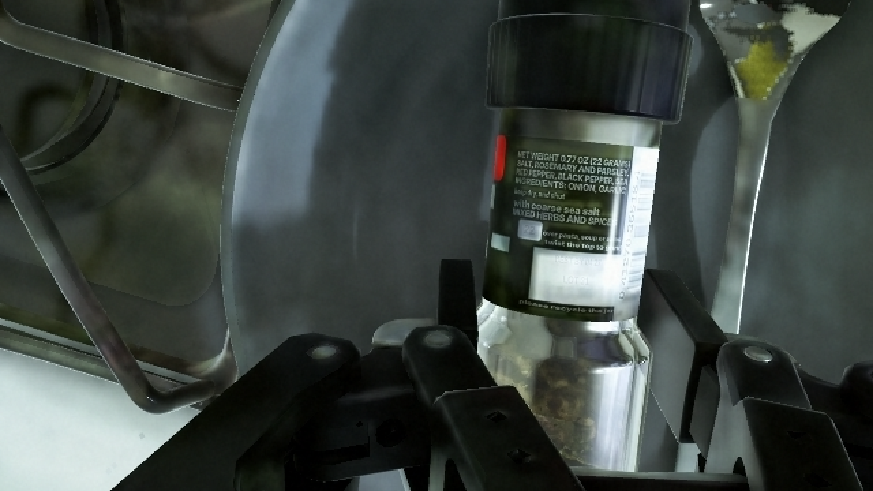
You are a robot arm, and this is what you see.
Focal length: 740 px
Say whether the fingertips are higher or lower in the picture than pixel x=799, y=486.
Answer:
higher
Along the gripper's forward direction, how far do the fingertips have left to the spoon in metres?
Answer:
0.024 m
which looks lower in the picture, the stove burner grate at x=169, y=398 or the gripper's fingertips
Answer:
the stove burner grate at x=169, y=398
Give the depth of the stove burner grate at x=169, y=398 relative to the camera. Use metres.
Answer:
0.228 m
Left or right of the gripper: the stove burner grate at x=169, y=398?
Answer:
left
